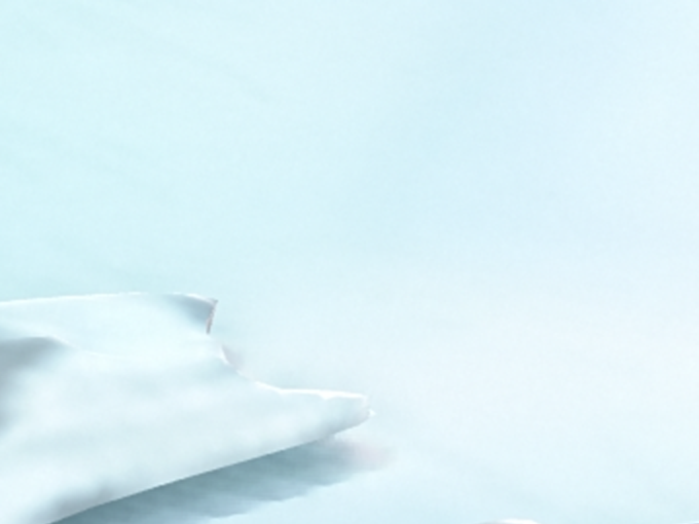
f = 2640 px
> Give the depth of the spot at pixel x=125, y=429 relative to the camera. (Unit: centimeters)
26 cm.
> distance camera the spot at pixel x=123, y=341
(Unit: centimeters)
27 cm.
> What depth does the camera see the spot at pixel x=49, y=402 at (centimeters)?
26 cm.
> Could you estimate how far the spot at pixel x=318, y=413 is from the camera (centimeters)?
27 cm.
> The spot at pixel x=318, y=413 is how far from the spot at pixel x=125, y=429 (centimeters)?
2 cm.
